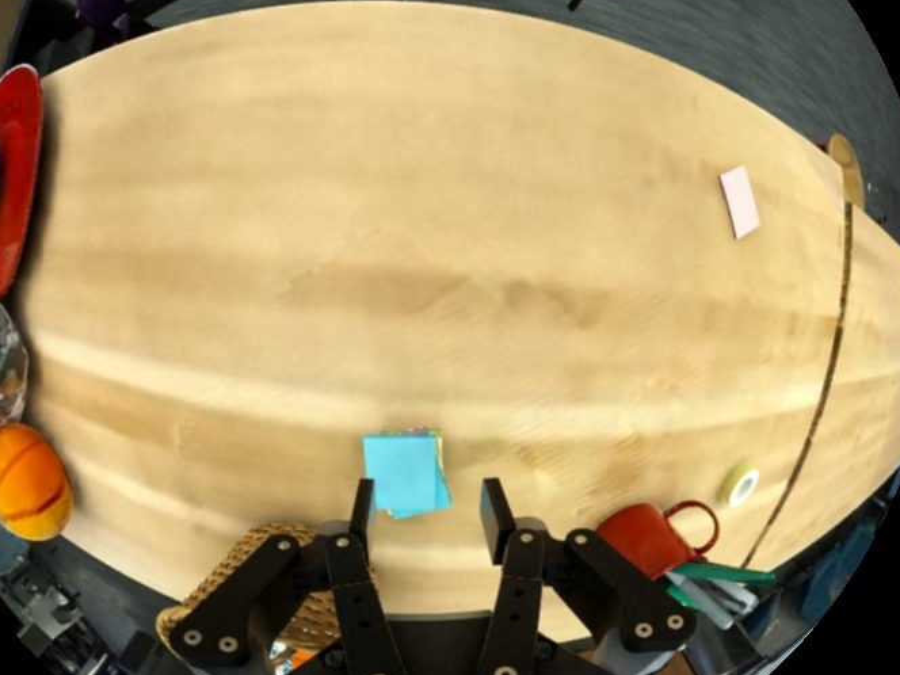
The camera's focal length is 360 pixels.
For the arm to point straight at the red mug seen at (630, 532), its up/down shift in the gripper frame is 97 millimetres down.
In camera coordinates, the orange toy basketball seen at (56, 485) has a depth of 199 millimetres.
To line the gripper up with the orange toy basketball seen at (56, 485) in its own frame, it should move 369 millimetres left and 111 millimetres down.
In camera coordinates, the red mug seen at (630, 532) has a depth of 197 millimetres.
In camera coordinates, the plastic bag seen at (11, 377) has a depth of 177 millimetres.
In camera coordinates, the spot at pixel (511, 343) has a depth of 212 millimetres.
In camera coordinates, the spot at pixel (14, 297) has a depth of 214 millimetres.
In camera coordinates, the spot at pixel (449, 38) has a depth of 190 millimetres.
